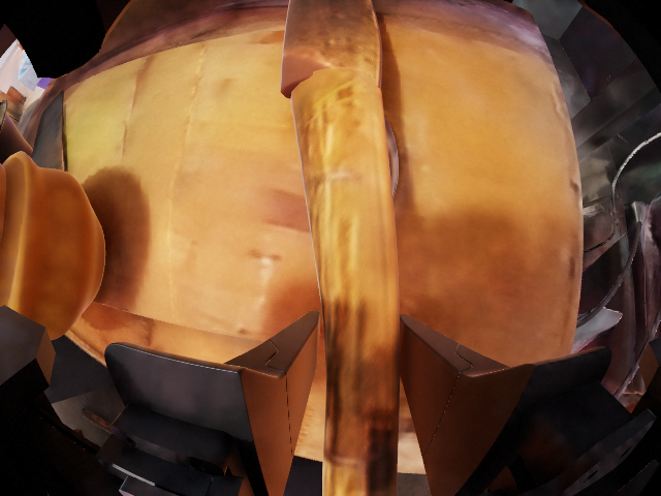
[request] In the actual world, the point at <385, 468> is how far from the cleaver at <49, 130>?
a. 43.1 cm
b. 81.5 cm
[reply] a
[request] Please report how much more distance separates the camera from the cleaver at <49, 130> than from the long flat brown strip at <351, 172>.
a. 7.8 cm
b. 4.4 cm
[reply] a
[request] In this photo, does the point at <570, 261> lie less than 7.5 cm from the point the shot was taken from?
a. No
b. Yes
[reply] a
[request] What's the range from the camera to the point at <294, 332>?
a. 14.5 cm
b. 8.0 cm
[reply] b
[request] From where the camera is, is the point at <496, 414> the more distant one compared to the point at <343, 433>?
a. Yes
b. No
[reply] b
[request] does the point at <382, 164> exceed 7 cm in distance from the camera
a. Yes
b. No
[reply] a
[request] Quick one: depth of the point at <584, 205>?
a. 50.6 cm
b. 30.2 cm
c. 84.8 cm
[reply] b
